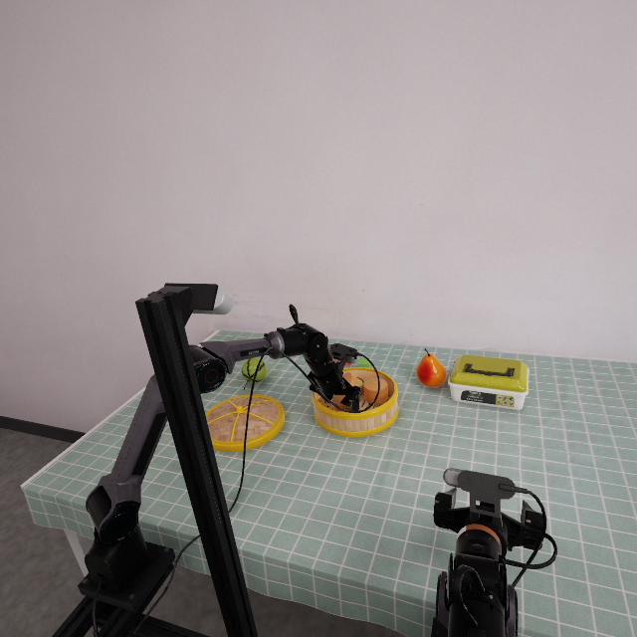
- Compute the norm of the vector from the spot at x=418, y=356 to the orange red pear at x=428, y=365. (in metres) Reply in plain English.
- I get 0.19 m.
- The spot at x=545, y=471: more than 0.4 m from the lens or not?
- yes
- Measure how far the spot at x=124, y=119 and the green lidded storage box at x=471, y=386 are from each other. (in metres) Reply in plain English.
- About 1.38 m, straight-line.
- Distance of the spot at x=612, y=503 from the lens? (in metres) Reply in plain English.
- I'd estimate 0.85 m.
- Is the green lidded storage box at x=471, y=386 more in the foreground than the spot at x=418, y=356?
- yes
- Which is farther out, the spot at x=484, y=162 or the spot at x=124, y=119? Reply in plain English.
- the spot at x=124, y=119
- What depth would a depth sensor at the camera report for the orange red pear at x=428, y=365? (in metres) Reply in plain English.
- Around 1.23 m.
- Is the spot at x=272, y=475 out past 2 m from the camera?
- no
